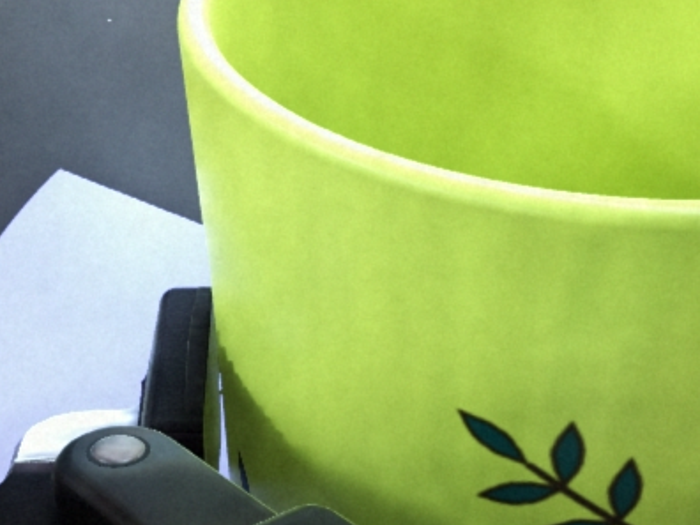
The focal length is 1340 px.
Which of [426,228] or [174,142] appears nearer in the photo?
[426,228]

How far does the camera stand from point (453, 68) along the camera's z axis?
0.18 meters

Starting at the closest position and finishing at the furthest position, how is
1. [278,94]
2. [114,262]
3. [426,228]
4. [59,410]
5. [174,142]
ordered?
[426,228] < [278,94] < [59,410] < [114,262] < [174,142]

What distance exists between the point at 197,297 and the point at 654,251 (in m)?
0.07

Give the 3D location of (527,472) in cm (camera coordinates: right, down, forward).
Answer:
(1.6, 1.8, 11.8)

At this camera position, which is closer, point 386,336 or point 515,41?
point 386,336

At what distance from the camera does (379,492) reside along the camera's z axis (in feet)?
0.42

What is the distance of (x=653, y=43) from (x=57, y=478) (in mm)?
102

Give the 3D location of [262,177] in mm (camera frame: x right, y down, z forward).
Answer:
(-8, -7, 117)

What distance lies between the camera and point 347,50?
17.1 centimetres

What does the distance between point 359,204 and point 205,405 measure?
0.04 meters

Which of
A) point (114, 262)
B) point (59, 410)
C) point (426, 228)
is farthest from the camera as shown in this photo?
point (114, 262)

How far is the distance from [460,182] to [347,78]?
7.2 centimetres

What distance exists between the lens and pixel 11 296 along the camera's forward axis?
0.24 meters

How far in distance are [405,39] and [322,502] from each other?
69 mm

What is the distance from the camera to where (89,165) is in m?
0.28

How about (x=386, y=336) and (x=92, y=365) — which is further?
(x=92, y=365)

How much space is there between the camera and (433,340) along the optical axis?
113 millimetres

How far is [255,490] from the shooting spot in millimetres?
147

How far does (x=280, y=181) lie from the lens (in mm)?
115

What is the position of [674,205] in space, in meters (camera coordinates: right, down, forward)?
(0.024, -0.004, 0.101)

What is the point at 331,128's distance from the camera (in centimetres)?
17.4

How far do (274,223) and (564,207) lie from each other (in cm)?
2.9
